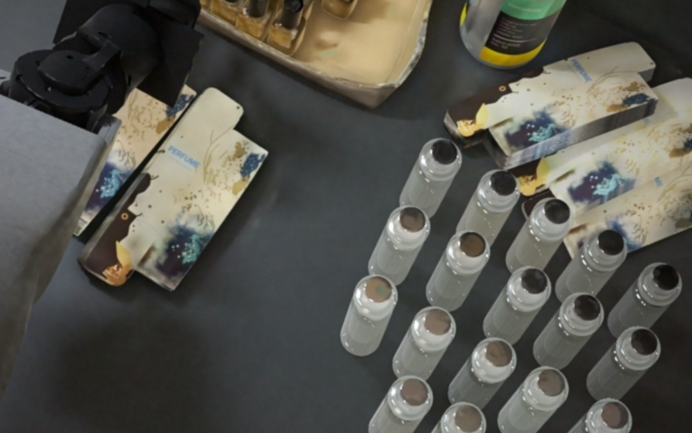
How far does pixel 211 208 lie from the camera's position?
1.475 metres

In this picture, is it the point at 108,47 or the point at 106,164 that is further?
the point at 106,164

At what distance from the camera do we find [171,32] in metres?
1.380

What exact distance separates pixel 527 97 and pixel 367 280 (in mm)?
249

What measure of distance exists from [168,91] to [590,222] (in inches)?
14.04

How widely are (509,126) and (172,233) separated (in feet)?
0.914

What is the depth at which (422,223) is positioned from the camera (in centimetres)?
140.1

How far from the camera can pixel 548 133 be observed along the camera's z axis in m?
1.518

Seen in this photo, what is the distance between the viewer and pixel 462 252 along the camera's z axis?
4.586 ft

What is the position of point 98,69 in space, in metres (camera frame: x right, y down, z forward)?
(-0.165, -0.098, 1.292)

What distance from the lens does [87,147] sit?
1.227m

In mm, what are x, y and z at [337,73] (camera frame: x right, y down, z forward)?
(-7, -114, 1553)

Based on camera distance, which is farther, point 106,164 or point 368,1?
point 368,1

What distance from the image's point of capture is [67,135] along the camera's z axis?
123.0cm

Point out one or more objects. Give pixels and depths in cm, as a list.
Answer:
- flat box [528,129]: 152.2 cm

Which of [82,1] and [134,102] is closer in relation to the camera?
[82,1]

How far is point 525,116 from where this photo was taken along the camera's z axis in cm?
153.0

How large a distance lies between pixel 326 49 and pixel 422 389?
1.094 ft
